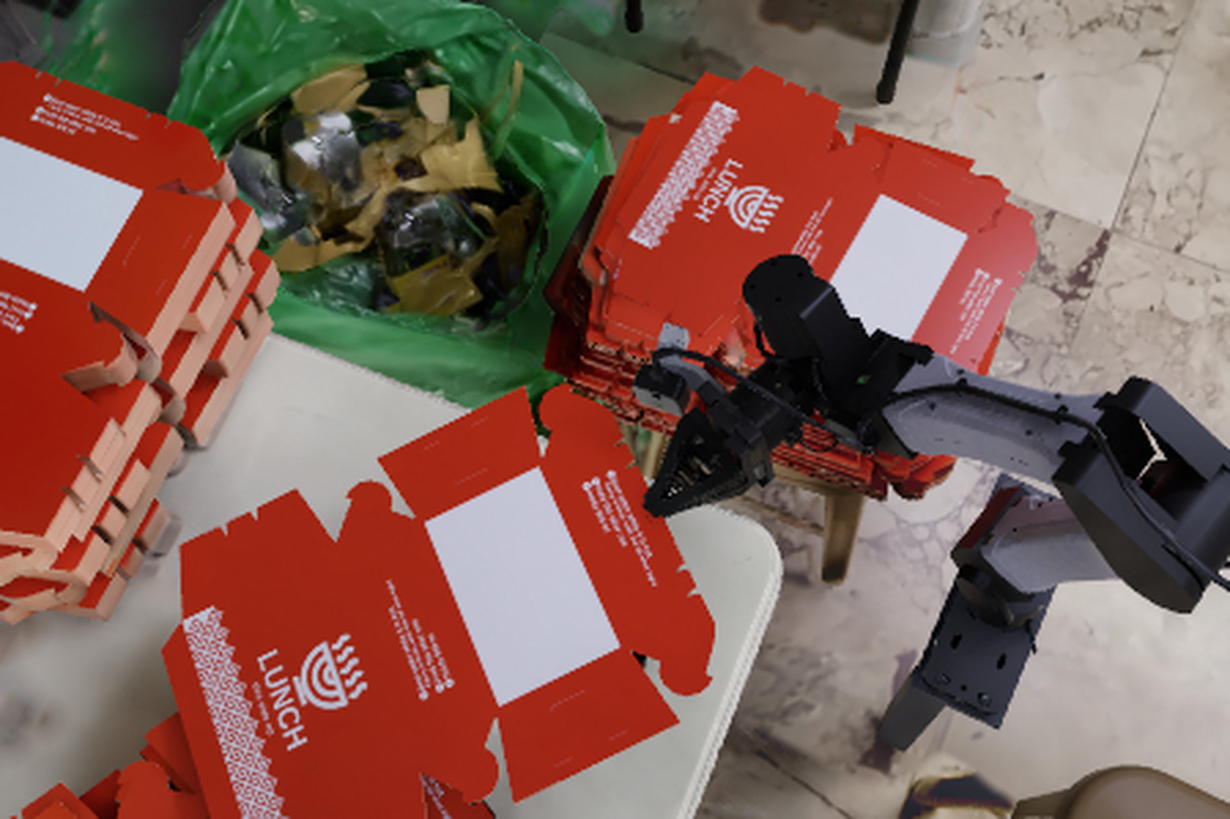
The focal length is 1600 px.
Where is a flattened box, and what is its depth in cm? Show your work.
Position in the image: (349, 634)
Endpoints: (189, 741), (668, 528)
Size in pixels = √((668 - 189)² + (741 - 528)²) = 524 px
Actual size ≈ 40.8 cm
Distance from the camera = focal length · actual size / size in pixels = 1600 · 40.8 / 524 = 124.6 cm
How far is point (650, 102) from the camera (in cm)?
245.1
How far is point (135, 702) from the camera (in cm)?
140.9
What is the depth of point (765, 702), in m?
2.080
